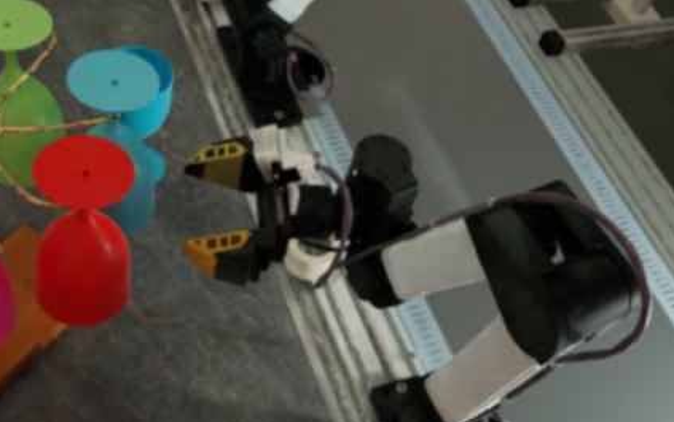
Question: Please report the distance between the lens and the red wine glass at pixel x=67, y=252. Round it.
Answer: around 0.77 meters

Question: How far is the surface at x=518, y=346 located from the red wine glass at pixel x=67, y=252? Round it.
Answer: around 0.38 meters

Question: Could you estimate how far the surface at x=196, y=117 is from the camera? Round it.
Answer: around 1.24 meters

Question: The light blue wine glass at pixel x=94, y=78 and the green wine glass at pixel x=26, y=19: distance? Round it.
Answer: around 0.10 meters

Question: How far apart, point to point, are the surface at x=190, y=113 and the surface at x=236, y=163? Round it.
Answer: around 0.33 meters

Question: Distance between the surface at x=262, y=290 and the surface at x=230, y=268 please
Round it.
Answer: around 0.23 meters

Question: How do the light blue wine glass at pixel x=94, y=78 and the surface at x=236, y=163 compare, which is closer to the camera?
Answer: the light blue wine glass at pixel x=94, y=78

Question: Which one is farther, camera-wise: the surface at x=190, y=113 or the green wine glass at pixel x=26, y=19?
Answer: the surface at x=190, y=113

